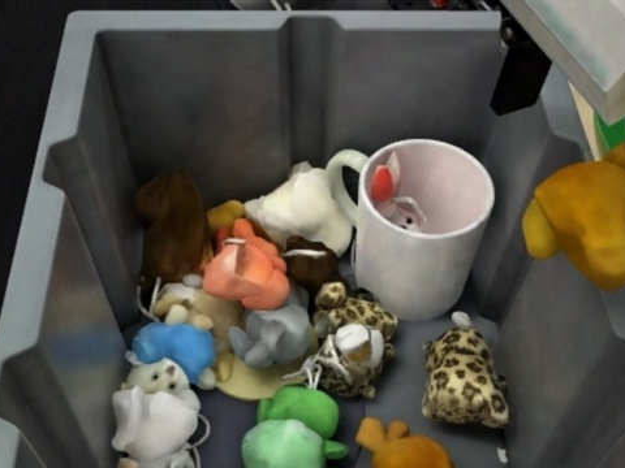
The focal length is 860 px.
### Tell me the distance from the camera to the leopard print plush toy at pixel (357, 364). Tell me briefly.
I'd estimate 48.9cm.

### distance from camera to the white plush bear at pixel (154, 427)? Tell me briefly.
I'd say 44.1cm.

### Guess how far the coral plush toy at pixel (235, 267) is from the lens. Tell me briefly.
It's roughly 49.2cm from the lens.

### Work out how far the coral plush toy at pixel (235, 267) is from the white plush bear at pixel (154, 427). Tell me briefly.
Looks like 10.2cm.

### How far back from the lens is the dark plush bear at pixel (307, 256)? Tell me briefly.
51.1cm or so.

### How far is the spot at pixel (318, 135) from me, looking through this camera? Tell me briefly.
It's roughly 54.6cm from the lens.

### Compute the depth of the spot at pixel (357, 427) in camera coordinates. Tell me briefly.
Maybe 49.2cm.

